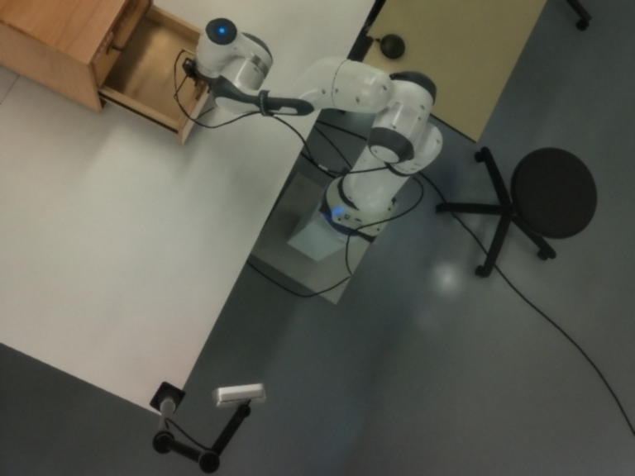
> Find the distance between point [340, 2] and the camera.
Close to 2.1 m.
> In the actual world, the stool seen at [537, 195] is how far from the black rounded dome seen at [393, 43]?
approx 0.8 m
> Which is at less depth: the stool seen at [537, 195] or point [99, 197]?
The nearer one is point [99, 197].
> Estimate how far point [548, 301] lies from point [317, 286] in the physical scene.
Estimated: 1.1 m.
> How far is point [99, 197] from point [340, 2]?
roughly 1.0 m
